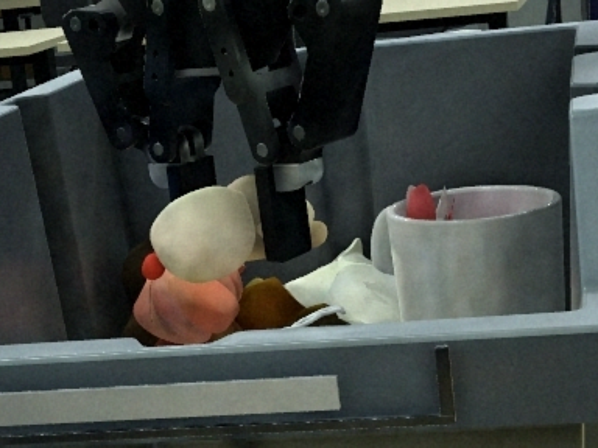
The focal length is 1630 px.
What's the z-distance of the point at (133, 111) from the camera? 657 mm
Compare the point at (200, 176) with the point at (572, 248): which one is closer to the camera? the point at (572, 248)
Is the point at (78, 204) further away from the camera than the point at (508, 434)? yes
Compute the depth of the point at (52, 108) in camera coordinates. 738 mm
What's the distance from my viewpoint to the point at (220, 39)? 598 mm
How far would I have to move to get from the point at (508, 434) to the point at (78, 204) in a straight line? 326 mm
